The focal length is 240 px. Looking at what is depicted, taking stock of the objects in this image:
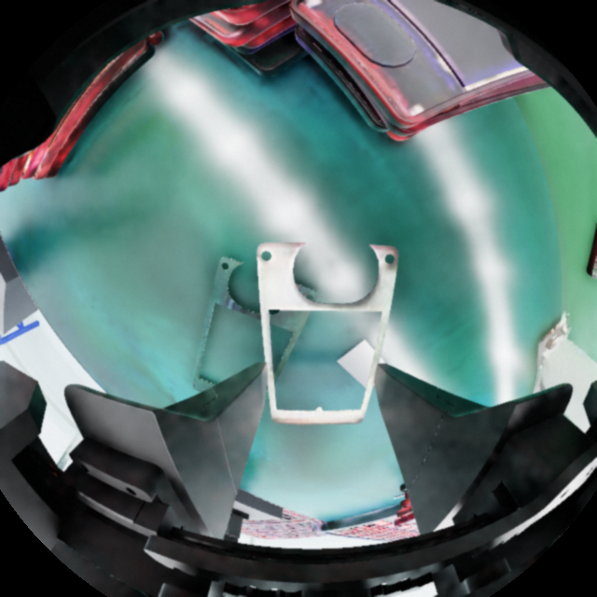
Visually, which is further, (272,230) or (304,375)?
(304,375)

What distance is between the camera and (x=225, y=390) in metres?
0.069

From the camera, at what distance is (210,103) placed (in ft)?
0.266

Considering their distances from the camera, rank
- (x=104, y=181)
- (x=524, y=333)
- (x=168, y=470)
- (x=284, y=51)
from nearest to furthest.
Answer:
1. (x=168, y=470)
2. (x=284, y=51)
3. (x=104, y=181)
4. (x=524, y=333)

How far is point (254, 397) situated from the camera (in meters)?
0.081

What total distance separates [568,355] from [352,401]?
7.65 inches

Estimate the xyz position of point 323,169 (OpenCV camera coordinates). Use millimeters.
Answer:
(11, -55, 94)

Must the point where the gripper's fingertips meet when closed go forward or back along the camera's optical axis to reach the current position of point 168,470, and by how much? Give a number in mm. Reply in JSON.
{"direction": "back", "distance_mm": 70}

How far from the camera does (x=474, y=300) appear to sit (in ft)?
0.383

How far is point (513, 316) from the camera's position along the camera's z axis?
12.0 centimetres

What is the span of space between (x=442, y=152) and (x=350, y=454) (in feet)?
0.746

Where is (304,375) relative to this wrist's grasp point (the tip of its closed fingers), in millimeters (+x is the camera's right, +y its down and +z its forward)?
(-6, 12, 36)

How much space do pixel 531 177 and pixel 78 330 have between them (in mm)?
331

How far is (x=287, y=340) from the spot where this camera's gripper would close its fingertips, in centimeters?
3.2

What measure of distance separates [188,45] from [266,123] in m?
0.068

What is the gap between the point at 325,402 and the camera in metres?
0.151

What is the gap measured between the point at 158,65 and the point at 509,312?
0.252 m

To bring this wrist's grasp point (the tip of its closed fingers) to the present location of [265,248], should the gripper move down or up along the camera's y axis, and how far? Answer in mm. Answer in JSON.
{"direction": "up", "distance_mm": 51}

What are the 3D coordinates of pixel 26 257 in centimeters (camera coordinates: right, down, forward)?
(-23.5, -3.5, 11.3)

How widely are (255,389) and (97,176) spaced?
0.466 ft

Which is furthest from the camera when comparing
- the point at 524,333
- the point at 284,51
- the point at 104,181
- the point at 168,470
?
the point at 524,333

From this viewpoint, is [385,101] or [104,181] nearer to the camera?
[385,101]

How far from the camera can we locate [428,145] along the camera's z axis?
0.086 meters

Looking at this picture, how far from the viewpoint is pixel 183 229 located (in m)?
0.107

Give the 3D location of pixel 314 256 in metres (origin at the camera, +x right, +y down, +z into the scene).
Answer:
(0.007, -0.019, 0.111)

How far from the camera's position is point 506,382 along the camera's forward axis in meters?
0.146
